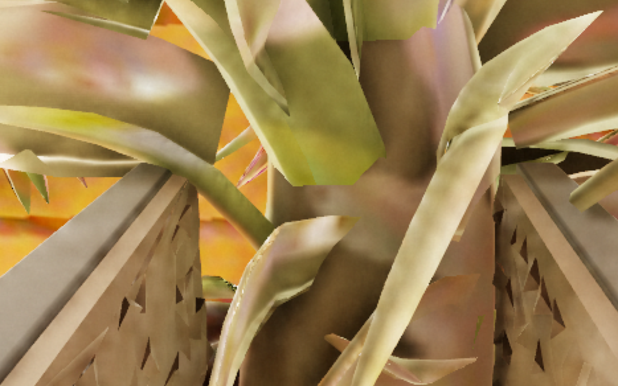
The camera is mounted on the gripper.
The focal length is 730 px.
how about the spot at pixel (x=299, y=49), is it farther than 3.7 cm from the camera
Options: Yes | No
Yes

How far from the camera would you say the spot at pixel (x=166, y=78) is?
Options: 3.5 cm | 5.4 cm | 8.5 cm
8.5 cm

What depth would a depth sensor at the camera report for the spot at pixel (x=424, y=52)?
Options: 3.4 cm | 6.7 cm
6.7 cm

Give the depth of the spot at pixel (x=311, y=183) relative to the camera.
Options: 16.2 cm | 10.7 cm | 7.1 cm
7.1 cm

